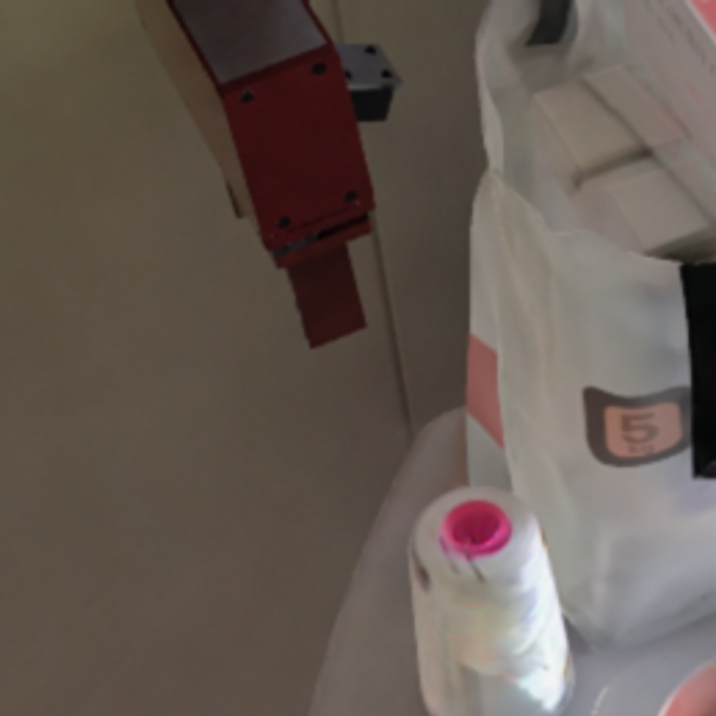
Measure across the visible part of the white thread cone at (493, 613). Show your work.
Actual size ≈ 5.8 cm
Opposite edges: (414, 622), (560, 607)
Apparent size = √((560 − 414)² + (622 − 607)²) = 147 px
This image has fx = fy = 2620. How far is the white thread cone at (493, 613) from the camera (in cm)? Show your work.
Distance = focal length × actual size / apparent size = 2620 × 5.8 / 147 = 103.4 cm
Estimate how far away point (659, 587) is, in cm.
109.1
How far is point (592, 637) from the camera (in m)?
1.101
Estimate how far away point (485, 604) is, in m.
1.009
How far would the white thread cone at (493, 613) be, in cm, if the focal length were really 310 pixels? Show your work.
Distance = focal length × actual size / apparent size = 310 × 5.8 / 147 = 12.2 cm
